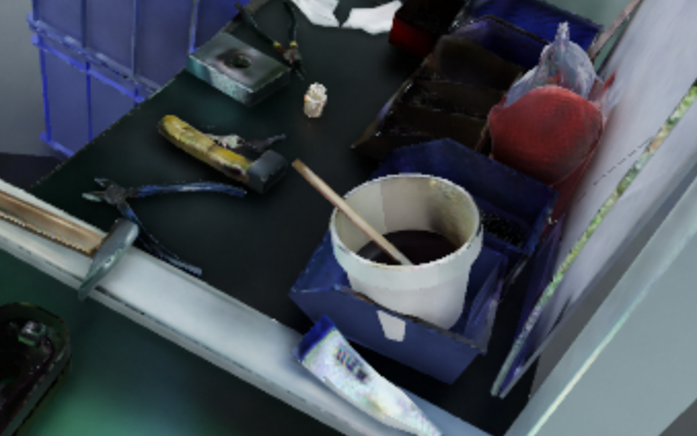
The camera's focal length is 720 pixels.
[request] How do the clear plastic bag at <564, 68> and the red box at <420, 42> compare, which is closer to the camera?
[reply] the clear plastic bag
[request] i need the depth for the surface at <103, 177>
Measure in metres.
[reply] roughly 0.74 metres
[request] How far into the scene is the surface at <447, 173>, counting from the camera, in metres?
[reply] roughly 0.81 metres
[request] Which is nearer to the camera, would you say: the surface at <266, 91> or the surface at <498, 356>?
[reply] the surface at <498, 356>
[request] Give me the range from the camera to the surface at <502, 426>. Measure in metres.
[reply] roughly 0.65 metres
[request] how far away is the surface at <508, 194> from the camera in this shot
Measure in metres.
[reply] roughly 0.78 metres
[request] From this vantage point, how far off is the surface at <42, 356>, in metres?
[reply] roughly 0.56 metres
